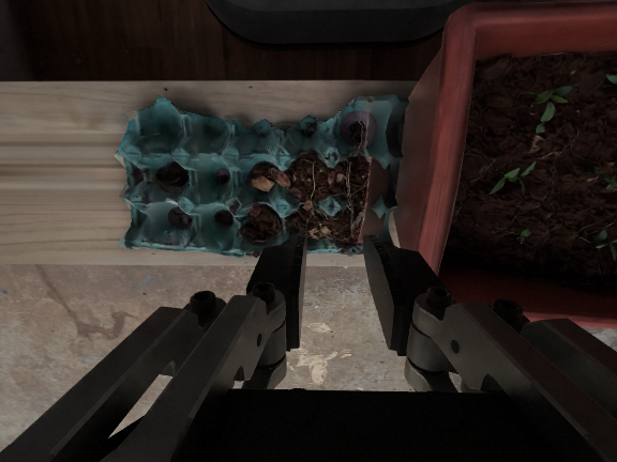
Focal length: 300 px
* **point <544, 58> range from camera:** 193 mm
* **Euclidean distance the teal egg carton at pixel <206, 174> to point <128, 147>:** 76 mm
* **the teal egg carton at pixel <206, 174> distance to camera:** 325 mm
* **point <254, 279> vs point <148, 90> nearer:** point <254, 279>
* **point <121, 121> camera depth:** 321 mm
